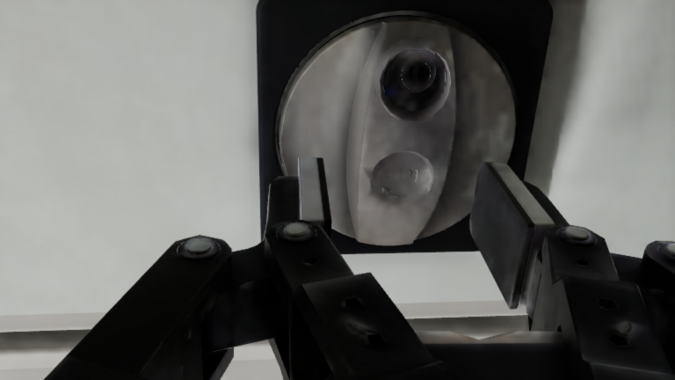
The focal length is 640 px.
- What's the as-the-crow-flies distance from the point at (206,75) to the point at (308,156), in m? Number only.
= 0.039
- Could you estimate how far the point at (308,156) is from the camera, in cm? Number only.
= 19.7
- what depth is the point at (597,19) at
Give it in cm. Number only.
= 19.3
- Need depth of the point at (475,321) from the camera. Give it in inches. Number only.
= 9.8
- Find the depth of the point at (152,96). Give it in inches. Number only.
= 7.5
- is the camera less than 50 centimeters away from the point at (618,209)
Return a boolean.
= true
